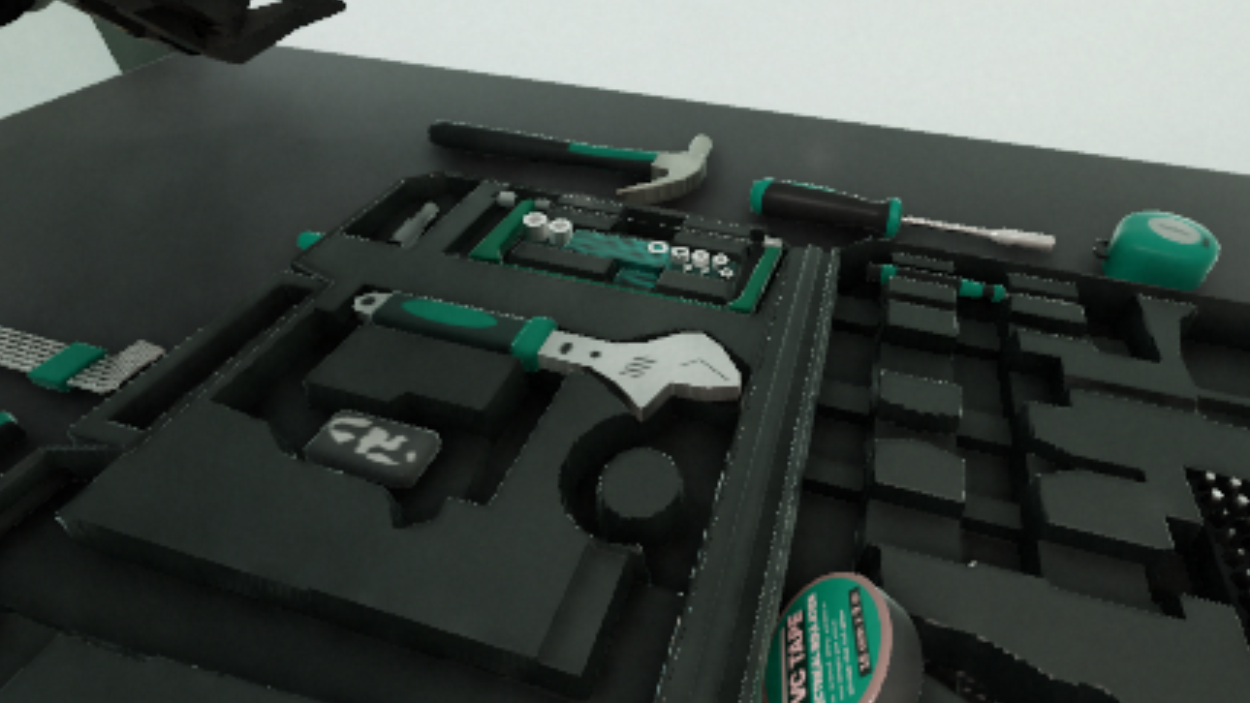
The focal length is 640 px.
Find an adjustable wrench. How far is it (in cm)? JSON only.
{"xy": [652, 361], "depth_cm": 29.9}
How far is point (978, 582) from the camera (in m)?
0.223
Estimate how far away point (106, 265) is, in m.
0.387
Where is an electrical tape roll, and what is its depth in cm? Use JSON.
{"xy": [838, 652], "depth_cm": 19.5}
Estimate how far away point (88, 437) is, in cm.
25.7
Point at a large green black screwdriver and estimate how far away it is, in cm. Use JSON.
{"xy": [768, 190], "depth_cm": 44.5}
